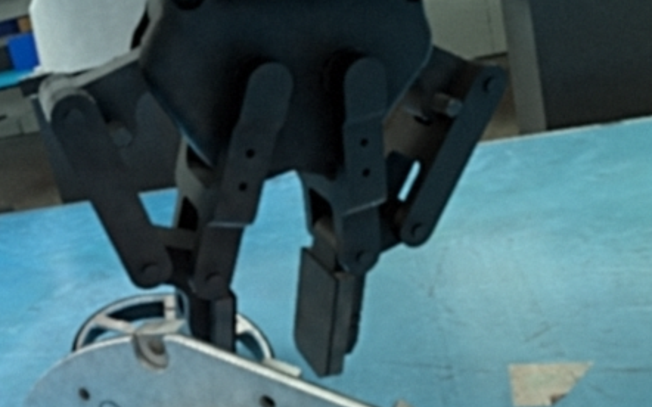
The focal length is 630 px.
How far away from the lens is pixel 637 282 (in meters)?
0.332

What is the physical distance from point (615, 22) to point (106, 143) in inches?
21.54

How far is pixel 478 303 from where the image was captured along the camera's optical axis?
332 millimetres

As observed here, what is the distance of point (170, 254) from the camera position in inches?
6.79

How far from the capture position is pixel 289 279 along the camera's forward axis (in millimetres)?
379

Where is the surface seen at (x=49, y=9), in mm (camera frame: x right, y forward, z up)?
(-297, 623, 209)

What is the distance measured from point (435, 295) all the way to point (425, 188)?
0.497 ft

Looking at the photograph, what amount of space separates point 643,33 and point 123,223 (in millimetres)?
554

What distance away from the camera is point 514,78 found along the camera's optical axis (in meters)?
0.735

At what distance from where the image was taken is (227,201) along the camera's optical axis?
0.163 meters

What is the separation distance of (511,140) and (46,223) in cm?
39.7

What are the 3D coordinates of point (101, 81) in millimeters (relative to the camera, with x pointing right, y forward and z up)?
(-55, 146, 30)

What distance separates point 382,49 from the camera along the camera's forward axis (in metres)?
0.175

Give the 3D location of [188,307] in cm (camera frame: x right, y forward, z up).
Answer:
(-4.0, 18.2, -3.0)

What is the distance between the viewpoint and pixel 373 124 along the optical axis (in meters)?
0.176

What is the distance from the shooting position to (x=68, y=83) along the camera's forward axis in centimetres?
14.5

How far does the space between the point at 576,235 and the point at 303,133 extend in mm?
248
